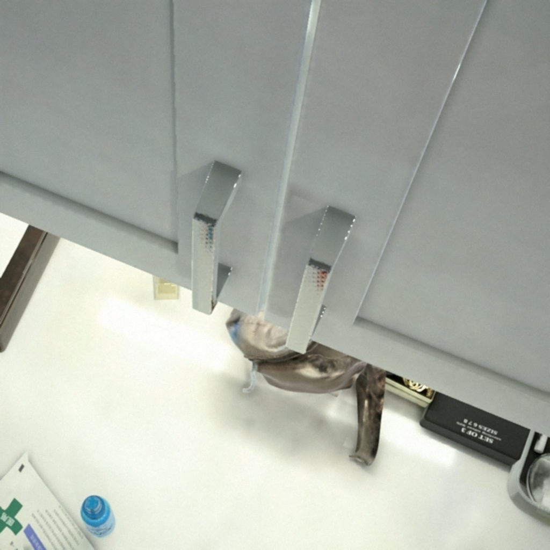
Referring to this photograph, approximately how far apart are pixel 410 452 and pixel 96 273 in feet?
1.331

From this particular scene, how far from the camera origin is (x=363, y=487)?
4.127ft

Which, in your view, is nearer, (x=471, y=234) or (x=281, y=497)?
(x=471, y=234)

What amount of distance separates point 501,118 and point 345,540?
0.847 meters

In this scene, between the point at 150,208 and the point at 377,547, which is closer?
the point at 150,208

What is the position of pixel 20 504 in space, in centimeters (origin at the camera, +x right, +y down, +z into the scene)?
(-26.7, 24.0, 121.8)

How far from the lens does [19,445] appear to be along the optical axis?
1248 millimetres

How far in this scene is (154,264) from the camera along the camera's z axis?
0.753 m

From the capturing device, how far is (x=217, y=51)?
488 mm

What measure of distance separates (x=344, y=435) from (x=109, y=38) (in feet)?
2.673

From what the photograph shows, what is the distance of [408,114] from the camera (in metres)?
0.474

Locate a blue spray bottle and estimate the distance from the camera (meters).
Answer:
[98, 521], 1.142 meters

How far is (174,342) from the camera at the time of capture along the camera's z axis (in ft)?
4.268

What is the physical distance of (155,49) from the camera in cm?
52.2

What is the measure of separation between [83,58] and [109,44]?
27mm

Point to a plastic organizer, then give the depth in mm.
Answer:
[518,496], 1236 mm

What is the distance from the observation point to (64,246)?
1333 millimetres

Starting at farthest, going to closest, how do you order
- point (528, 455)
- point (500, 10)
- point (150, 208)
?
point (528, 455)
point (150, 208)
point (500, 10)

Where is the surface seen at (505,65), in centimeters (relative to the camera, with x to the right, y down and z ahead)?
(8.6, -7.8, 43.2)
